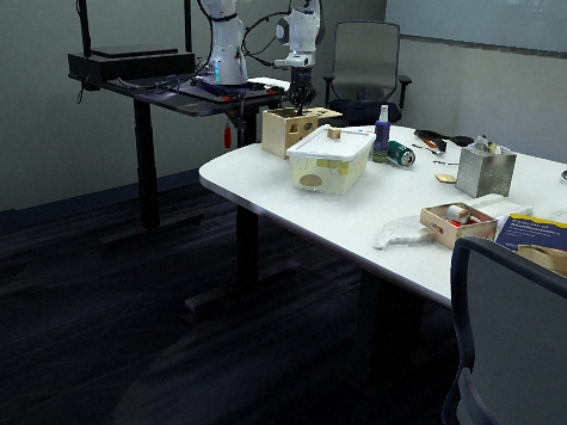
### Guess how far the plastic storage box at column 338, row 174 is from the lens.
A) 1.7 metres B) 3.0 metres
A

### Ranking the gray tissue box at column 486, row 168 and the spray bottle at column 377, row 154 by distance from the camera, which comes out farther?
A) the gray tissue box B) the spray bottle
B

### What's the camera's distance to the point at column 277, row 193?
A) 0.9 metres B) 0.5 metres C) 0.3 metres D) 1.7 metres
D

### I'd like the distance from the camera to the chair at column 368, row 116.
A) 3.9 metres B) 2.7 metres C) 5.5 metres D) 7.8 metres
A

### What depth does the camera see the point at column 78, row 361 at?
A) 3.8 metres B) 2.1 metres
B

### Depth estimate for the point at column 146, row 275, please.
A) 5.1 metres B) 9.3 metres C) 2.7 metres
C

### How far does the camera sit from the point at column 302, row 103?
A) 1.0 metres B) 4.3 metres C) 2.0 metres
C

